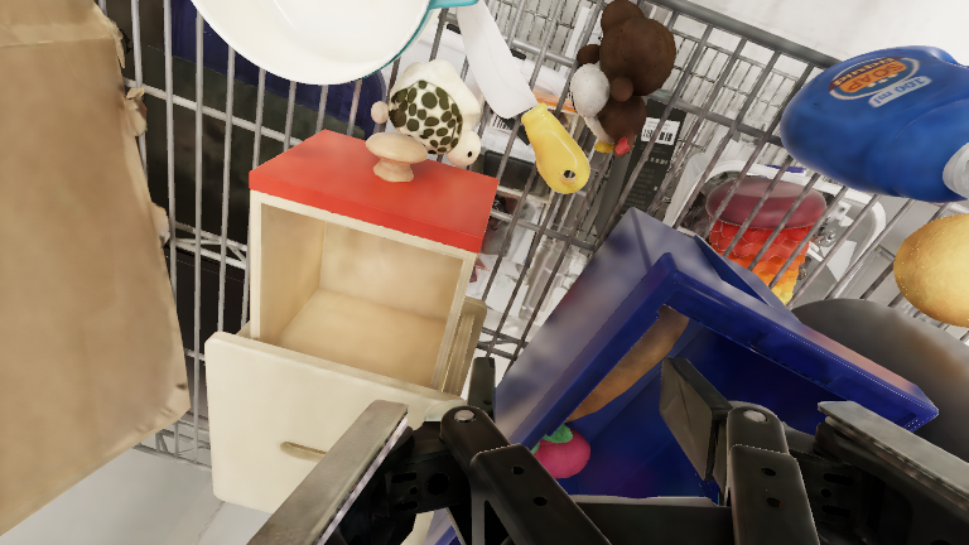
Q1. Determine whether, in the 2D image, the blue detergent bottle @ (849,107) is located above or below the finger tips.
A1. above

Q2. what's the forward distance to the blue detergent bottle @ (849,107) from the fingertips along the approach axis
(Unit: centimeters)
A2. around 7 centimetres

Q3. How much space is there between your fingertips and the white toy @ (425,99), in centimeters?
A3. around 18 centimetres

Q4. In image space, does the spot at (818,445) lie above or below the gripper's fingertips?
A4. below

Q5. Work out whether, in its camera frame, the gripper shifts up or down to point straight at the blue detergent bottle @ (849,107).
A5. up

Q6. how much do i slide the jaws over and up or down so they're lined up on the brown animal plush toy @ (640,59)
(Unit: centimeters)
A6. 4 centimetres to the right and 12 centimetres up

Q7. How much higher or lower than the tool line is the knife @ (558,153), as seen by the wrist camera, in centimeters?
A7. 8 centimetres up

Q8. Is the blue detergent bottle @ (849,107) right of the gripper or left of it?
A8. right

